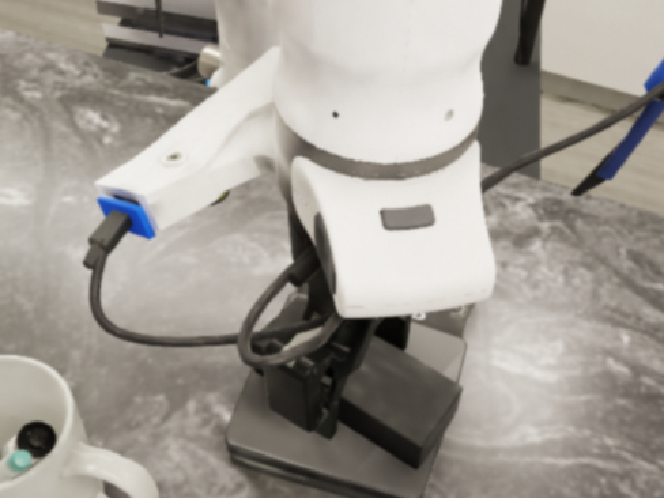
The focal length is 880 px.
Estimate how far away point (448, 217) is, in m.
0.349
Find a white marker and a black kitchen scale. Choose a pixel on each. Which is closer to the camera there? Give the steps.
White marker: pixel (23, 463), depth ≈ 40.0 cm
Black kitchen scale: pixel (365, 467), depth ≈ 51.8 cm
Comparison: 40.0 < 51.8
Closer to the camera: white marker
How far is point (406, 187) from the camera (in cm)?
35.1
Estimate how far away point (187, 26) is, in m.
1.194
